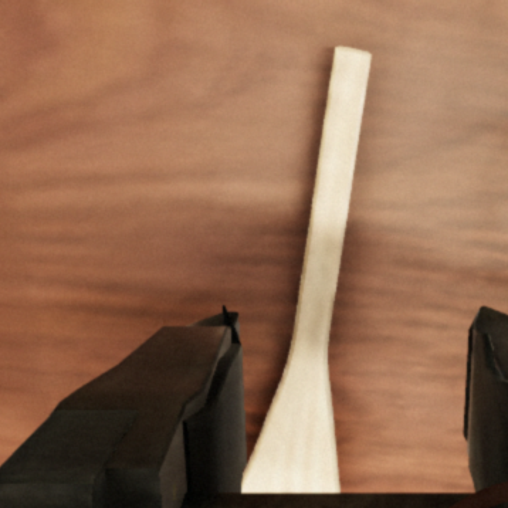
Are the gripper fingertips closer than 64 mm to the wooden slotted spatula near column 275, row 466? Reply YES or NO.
YES
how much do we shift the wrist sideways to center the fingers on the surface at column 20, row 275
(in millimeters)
Around 75 mm left.
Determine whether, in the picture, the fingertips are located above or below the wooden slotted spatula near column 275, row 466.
In the picture, the fingertips are above the wooden slotted spatula near column 275, row 466.
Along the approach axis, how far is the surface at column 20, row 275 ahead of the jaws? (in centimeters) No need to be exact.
4 cm along the approach axis.
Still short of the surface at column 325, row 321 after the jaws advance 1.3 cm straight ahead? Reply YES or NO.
YES
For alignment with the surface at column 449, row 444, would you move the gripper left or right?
From what I can see, right.
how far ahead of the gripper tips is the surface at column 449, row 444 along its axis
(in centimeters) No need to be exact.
Around 4 cm to go.
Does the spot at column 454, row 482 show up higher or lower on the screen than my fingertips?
In the shot, the spot at column 454, row 482 appears lower than the fingertips.
